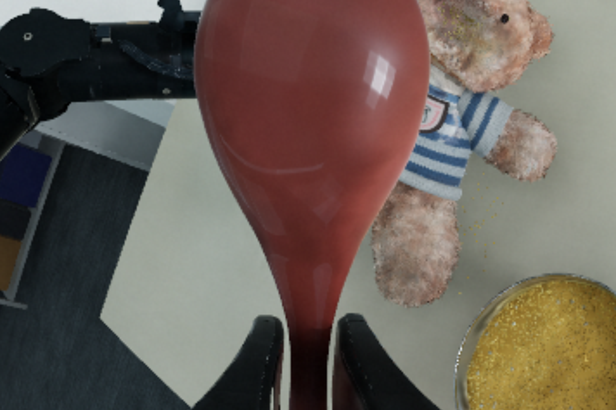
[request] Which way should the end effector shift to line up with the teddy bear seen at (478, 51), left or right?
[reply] right
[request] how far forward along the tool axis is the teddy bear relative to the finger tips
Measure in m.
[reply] Still 0.287 m.
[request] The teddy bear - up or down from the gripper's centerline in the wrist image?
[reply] Up, in the camera frame.
